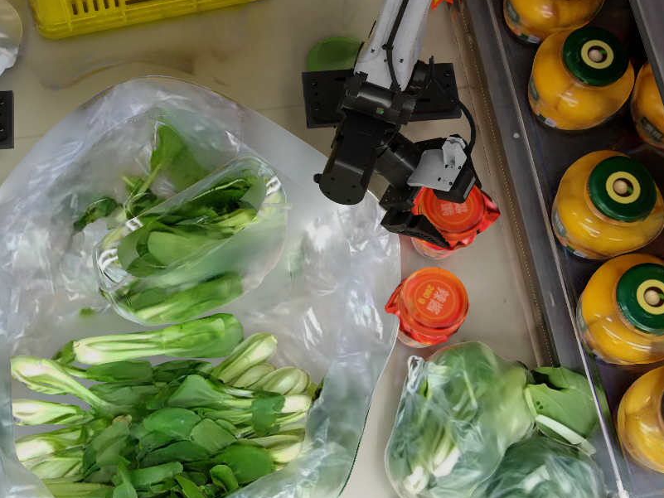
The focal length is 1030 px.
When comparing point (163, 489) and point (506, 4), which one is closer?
point (163, 489)

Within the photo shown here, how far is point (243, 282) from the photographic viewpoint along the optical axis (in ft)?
4.432

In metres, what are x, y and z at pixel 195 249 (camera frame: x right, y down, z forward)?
(-0.172, 0.001, 1.295)

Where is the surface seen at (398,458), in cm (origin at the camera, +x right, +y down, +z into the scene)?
(8.1, 25.6, 128.5)

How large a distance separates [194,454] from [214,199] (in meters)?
0.324

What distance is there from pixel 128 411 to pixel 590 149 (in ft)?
2.333

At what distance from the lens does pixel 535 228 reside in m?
1.386

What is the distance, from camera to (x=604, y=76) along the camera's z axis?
1311 mm

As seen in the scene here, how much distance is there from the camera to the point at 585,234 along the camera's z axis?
4.215 feet

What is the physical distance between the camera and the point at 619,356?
124.5 cm

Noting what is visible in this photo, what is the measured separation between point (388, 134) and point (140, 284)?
1.157ft

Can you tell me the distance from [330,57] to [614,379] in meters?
0.615

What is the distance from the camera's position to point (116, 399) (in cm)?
130.0

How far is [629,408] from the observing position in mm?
1233

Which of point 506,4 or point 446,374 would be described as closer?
point 446,374

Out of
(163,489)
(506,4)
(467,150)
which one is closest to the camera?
(163,489)

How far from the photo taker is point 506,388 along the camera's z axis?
1.304m
